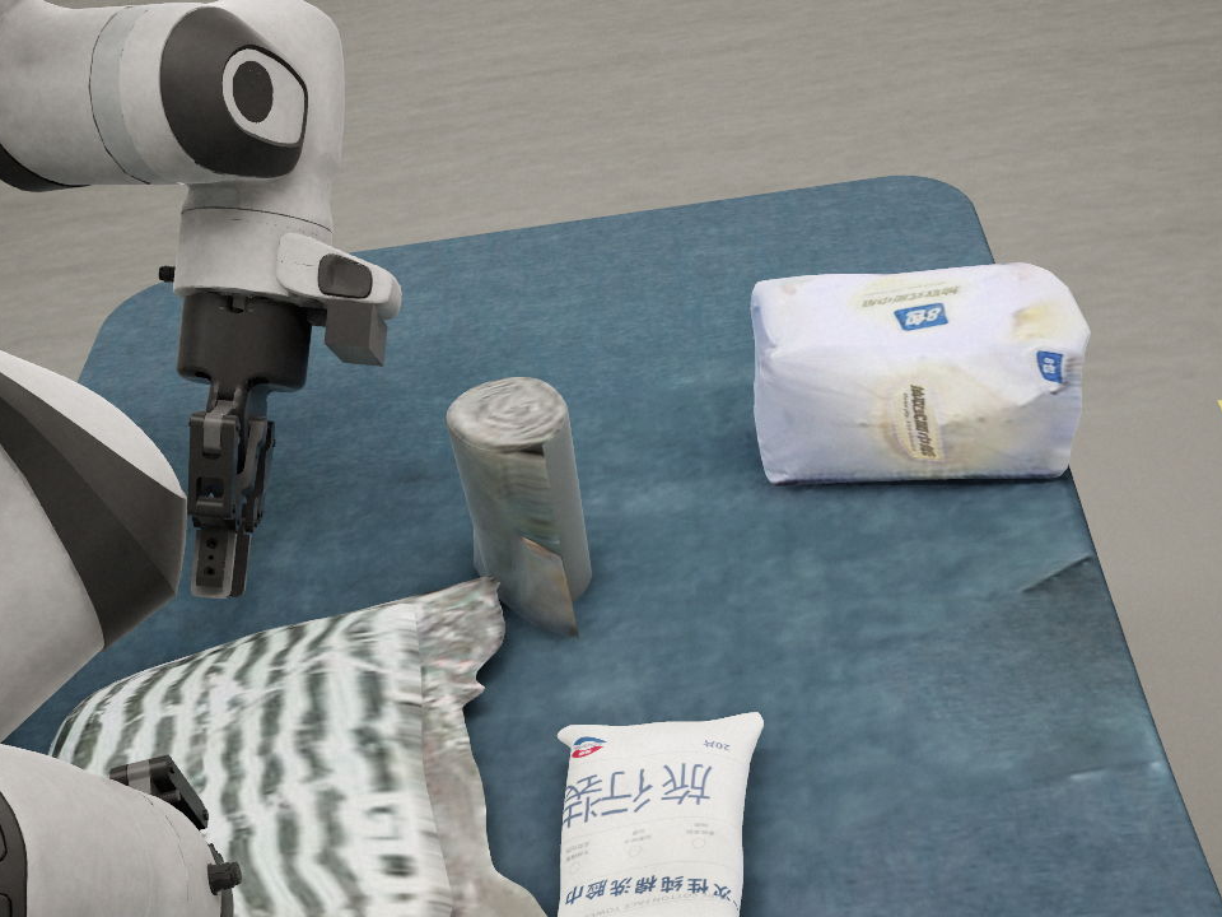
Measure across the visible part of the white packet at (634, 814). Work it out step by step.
Physical size ≈ 8.8 cm
Edge pixels: (564, 814), (743, 814)
Size in pixels = 743 - 564 = 179 px
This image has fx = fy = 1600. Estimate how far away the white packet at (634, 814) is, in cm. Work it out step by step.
Distance from the camera = focal length · physical size / size in pixels = 1600 · 8.8 / 179 = 78.7 cm
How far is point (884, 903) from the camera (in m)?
0.769
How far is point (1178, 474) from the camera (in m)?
2.049
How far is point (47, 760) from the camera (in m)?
0.481
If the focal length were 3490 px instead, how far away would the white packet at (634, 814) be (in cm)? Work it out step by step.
Distance from the camera = focal length · physical size / size in pixels = 3490 · 8.8 / 179 = 171.6 cm
